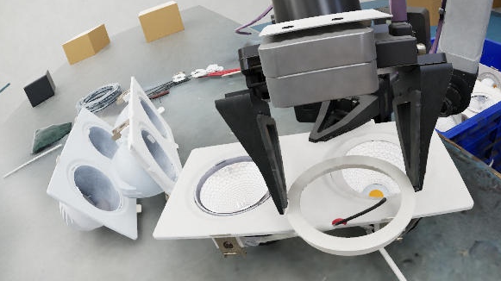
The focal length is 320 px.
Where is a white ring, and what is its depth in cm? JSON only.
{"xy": [348, 160], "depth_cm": 23.0}
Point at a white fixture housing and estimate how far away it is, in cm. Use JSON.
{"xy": [150, 144], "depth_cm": 43.3}
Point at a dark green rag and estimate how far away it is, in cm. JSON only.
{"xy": [52, 135], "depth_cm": 73.2}
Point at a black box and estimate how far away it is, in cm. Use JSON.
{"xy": [39, 94], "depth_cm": 112.9}
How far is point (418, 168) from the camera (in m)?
0.185
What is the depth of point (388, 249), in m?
0.313
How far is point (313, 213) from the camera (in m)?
0.243
